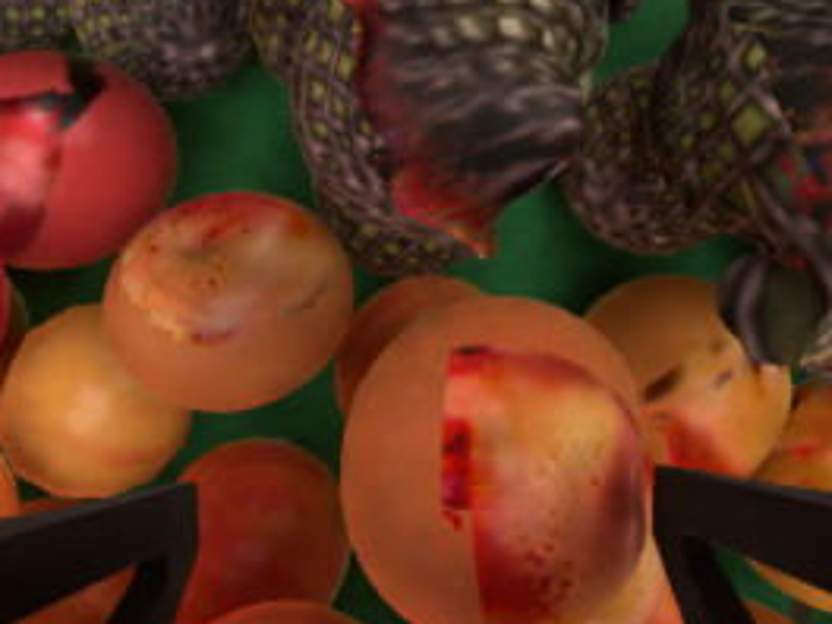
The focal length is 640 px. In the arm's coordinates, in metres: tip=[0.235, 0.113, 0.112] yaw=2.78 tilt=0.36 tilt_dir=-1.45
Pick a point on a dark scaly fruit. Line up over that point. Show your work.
Dark scaly fruit: pixel (789, 96)
Where the gripper would land: (468, 456)
Offset right in the image ≈ 0.077 m
Offset up in the image ≈ 0.082 m
Image right, in the arm's axes = (cos(yaw), sin(yaw)) = (cos(2.78), sin(2.78)) = (-0.935, 0.354)
Image up, in the arm's axes = (-sin(yaw), cos(yaw)) = (-0.354, -0.935)
Move = offset right * image right + offset up * image up = 0.077 * (-0.935, 0.354) + 0.082 * (-0.354, -0.935) = (-0.101, -0.049) m
Target = tip + move = (0.235, 0.113) + (-0.101, -0.049) = (0.134, 0.064) m
Distance to move = sqrt((-0.101)^2 + (-0.049)^2) = 0.112 m
Lined up before moving (within 0.02 m)? 0.112 >= 0.02, so no
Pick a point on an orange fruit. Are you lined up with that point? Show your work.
Orange fruit: pixel (231, 323)
Where the gripper would land: (468, 456)
Offset right in the image ≈ -0.067 m
Offset up in the image ≈ 0.040 m
Image right, in the arm's axes = (cos(yaw), sin(yaw)) = (cos(2.78), sin(2.78)) = (-0.935, 0.354)
Image up, in the arm's axes = (-sin(yaw), cos(yaw)) = (-0.354, -0.935)
Move = offset right * image right + offset up * image up = -0.067 * (-0.935, 0.354) + 0.040 * (-0.354, -0.935) = (0.048, -0.061) m
Target = tip + move = (0.235, 0.113) + (0.048, -0.061) = (0.283, 0.052) m
Distance to move = sqrt(0.048^2 + (-0.061)^2) = 0.078 m
Lined up (within 0.02 m)? 0.078 >= 0.02, so no
